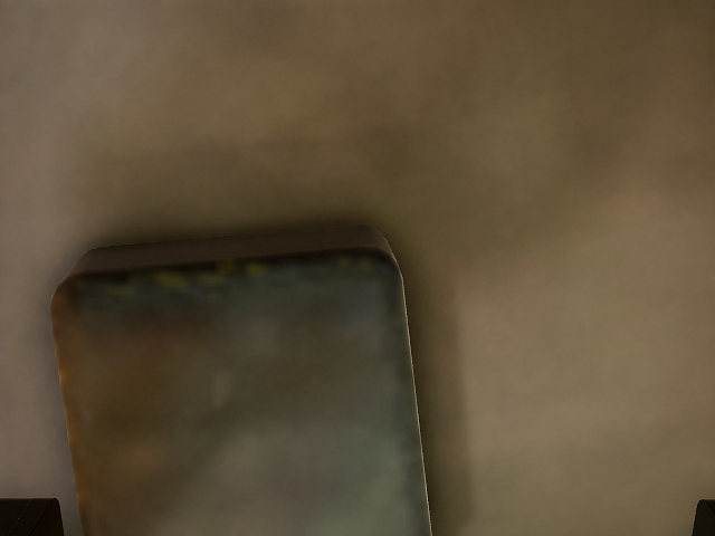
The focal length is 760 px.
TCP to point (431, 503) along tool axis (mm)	10
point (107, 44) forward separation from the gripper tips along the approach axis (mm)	5
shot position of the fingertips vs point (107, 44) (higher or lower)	lower
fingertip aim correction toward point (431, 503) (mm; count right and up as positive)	10, -8
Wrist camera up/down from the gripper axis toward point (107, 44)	up
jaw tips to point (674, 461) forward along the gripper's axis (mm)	15
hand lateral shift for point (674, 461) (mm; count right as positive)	52
